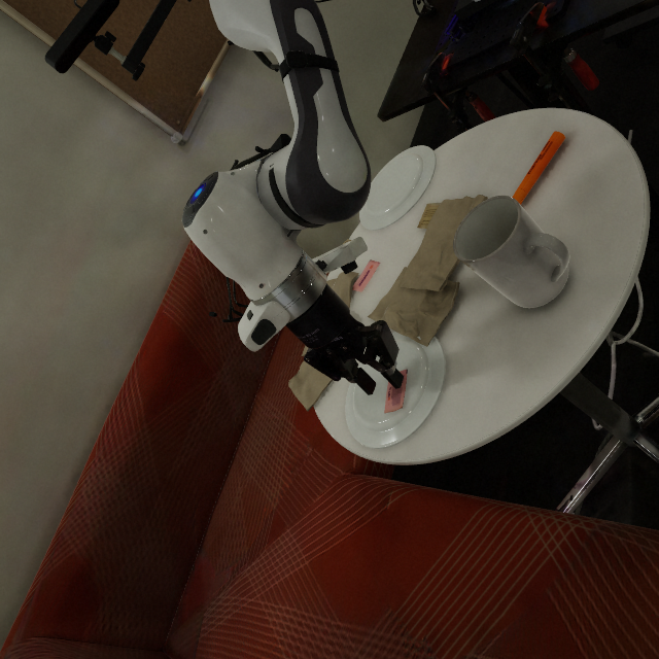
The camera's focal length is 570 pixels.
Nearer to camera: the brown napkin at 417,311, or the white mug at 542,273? The white mug.
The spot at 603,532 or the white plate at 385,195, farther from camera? The white plate at 385,195.
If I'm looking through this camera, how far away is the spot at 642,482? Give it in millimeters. Roughly 1245 millimetres.
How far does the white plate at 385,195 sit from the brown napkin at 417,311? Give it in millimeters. Roughly 321 millimetres.
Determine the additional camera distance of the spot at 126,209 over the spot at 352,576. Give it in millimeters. Roughly 609 millimetres.
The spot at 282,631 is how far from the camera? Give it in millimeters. Roughly 1144 millimetres.
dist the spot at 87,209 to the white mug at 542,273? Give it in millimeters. Roughly 1360 millimetres.
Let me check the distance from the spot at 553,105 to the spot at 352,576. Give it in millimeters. Roughly 1004 millimetres.
